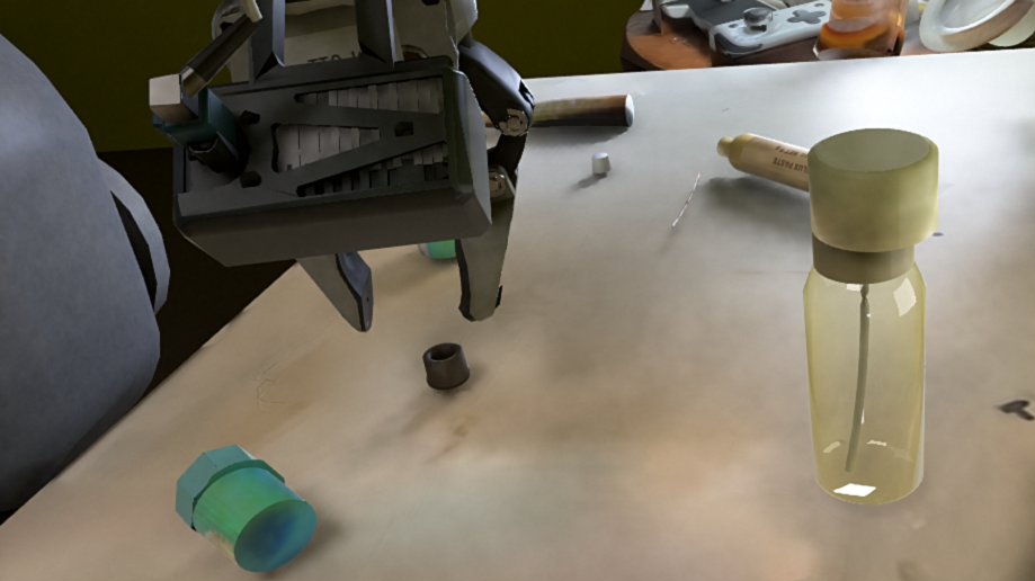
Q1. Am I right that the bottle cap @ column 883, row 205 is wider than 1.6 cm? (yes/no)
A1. yes

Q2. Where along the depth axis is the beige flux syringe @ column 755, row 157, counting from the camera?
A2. approximately 49.0 cm

